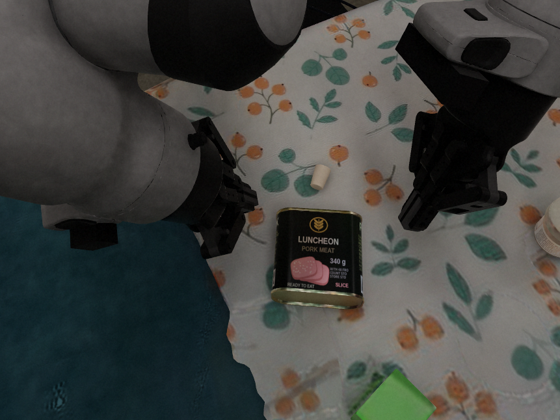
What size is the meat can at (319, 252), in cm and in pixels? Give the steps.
True size ≈ 10.6 cm
Edges: (316, 306), (323, 209)
Apparent size = sqrt((323 - 316)^2 + (306 - 209)^2) = 97 px
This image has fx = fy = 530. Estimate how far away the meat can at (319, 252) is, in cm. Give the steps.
Depth = focal length * true size / apparent size = 530 * 10.6 / 97 = 57.9 cm
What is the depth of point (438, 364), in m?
0.54
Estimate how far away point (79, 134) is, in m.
0.26
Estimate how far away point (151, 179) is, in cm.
32.2
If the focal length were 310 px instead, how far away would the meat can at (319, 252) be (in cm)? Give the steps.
Depth = focal length * true size / apparent size = 310 * 10.6 / 97 = 33.9 cm
